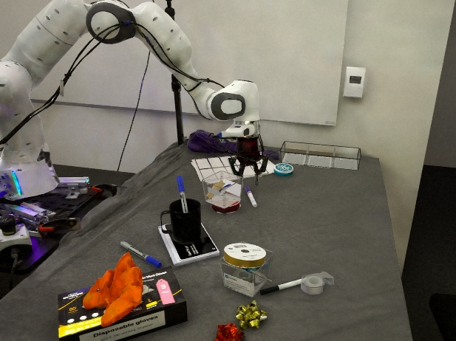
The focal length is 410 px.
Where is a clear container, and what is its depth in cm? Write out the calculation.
Position in the image: (233, 194)
Edges: (201, 182), (240, 195)
Apparent size = √((240 - 201)² + (195 - 182)²) = 41 px
True size ≈ 13.5 cm
Depth = focal length · true size / apparent size = 410 · 13.5 / 41 = 135.0 cm
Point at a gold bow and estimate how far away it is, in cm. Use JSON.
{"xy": [253, 319], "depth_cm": 90.0}
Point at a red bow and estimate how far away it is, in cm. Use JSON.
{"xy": [231, 334], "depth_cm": 84.3}
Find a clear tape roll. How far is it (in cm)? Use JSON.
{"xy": [313, 287], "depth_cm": 98.0}
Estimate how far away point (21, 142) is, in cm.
116.8
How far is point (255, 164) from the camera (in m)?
1.39
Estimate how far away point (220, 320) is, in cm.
90.1
